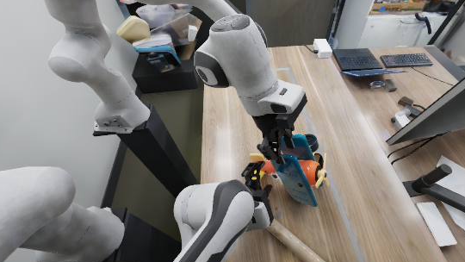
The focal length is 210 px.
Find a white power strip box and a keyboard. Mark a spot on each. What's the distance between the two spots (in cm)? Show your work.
White power strip box: pixel (326, 49), depth ≈ 122.1 cm
Keyboard: pixel (416, 60), depth ≈ 127.6 cm
Difference across the image ≈ 55.9 cm
Depth difference = 127.6 − 122.1 = 5.5 cm
Total distance = √(difference across the image² + depth difference²) = √(55.9² + 5.5²) = 56.2 cm
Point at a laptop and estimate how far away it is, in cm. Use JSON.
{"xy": [349, 61], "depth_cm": 126.4}
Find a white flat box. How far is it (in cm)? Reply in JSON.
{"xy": [433, 216], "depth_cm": 71.4}
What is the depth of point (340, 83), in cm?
111.5
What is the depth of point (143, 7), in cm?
186.1
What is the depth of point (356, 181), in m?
0.783
